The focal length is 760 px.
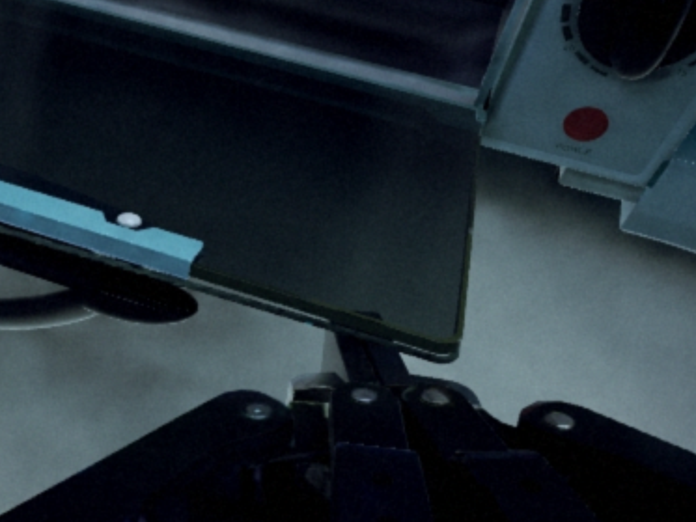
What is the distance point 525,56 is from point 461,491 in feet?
0.584

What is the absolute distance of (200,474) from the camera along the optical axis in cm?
10.3

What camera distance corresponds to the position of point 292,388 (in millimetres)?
135

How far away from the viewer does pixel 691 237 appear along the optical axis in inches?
11.46

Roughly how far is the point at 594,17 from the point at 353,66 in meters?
0.080

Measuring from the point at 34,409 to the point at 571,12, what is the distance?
0.644 ft

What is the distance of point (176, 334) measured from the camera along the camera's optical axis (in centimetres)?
24.0

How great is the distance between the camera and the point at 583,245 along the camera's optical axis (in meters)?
0.300

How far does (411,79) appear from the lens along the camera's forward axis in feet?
0.924

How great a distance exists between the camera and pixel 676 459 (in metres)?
0.119

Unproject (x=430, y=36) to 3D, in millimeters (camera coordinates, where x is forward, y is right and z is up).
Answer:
(316, 30, 88)

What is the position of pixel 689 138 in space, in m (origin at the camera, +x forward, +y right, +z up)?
(0.280, 0.110, 0.040)

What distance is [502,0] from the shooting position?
0.997ft

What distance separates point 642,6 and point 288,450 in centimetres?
16.5

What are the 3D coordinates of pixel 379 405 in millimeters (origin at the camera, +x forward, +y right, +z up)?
(124, 5, -24)

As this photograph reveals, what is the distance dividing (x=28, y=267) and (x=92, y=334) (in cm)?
7.9

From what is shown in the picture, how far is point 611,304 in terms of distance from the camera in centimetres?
28.3
